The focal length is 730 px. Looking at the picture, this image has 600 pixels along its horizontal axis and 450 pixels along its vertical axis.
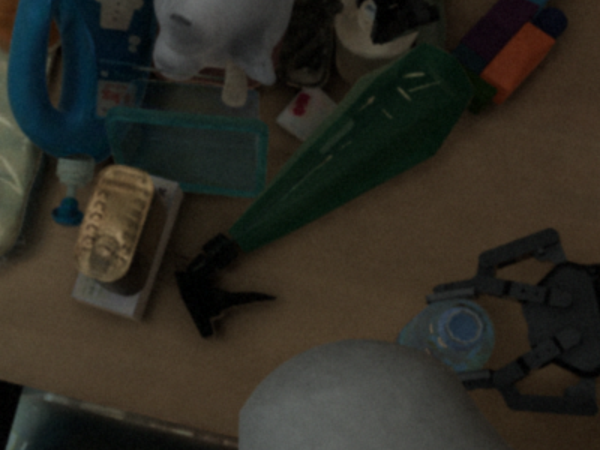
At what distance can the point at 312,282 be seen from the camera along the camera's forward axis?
67.6 centimetres

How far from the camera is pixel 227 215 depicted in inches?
27.22

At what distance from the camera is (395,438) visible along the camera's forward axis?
0.253 meters

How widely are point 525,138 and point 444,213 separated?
0.108 meters

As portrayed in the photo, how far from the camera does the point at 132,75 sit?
67.8 centimetres

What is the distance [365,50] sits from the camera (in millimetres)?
680

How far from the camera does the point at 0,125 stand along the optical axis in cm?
68.4

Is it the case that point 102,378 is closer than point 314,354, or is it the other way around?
point 314,354

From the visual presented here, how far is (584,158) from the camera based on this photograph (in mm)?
712

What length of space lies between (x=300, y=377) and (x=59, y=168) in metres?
0.435

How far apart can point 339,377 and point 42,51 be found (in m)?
0.468

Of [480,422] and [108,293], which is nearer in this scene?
[480,422]

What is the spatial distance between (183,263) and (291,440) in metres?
0.426

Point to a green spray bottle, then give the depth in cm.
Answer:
(411, 129), 63.6 cm

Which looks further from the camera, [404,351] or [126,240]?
[126,240]

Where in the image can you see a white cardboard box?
(90, 294)

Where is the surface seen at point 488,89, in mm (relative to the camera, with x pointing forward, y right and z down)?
(696, 172, -125)

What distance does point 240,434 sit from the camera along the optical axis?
30.0 centimetres

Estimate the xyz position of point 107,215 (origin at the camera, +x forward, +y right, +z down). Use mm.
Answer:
(589, -160, -8)
